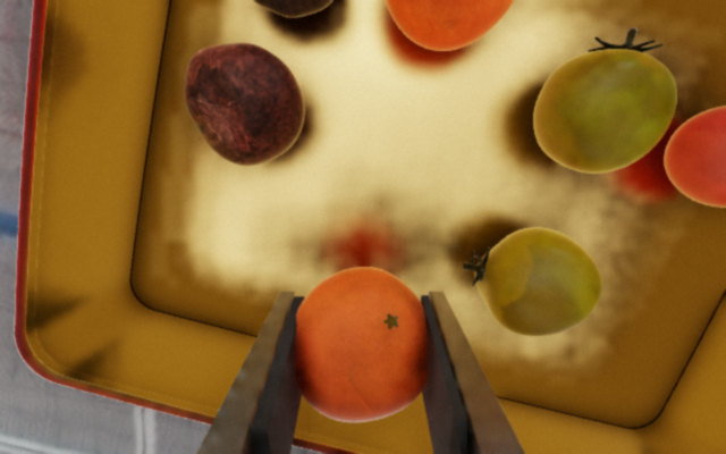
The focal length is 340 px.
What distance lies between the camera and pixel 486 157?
12.8cm

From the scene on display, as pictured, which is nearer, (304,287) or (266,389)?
(266,389)

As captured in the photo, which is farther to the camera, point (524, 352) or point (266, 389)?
point (524, 352)

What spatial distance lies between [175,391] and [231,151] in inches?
2.99

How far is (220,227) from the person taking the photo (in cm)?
13.3

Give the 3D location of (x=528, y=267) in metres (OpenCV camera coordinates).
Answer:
(0.050, 0.012, 0.102)

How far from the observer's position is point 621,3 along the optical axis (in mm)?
118

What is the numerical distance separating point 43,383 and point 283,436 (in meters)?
0.143

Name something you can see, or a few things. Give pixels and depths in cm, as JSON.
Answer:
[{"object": "orange mandarin", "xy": [337, 319], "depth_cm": 8.0}, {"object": "reddish-brown vegetable", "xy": [261, 122], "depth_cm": 9.7}, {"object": "green tomato", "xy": [564, 289], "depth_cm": 9.9}]

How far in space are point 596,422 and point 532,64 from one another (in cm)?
15.5

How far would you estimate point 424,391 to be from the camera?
89 millimetres

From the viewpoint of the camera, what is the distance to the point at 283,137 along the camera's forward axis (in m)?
0.104

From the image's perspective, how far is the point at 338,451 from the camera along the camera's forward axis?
96 millimetres

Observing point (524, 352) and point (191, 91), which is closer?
point (191, 91)

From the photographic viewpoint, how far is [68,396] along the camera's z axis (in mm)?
145

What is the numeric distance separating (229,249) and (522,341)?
0.128 m

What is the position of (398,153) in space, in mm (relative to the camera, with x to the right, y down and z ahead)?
(14, -28, 128)

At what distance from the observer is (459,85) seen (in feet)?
0.404
